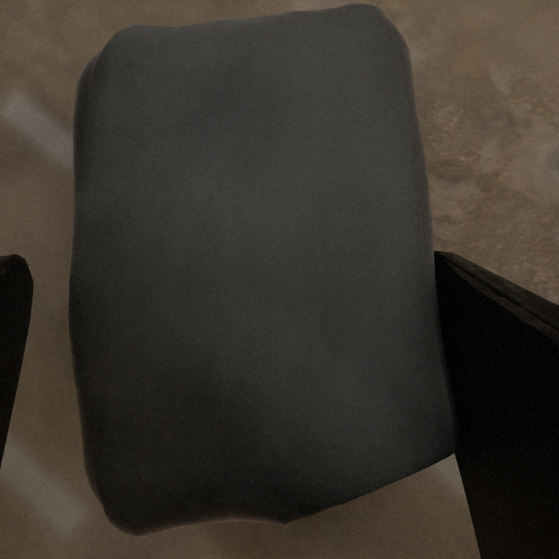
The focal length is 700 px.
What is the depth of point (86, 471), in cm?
12.9
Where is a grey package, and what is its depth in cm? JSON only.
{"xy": [204, 231], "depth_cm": 12.9}
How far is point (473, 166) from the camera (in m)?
0.257
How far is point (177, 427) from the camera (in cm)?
12.1
